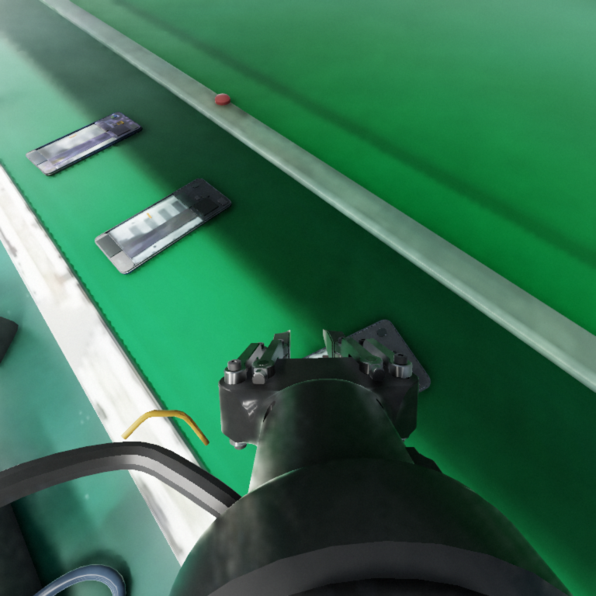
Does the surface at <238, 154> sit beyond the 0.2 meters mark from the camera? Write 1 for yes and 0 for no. 1
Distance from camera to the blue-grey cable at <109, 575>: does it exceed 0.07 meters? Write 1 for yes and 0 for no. 1
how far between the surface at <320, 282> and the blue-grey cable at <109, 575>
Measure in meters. 0.281 meters
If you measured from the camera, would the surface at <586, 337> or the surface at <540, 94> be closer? the surface at <586, 337>
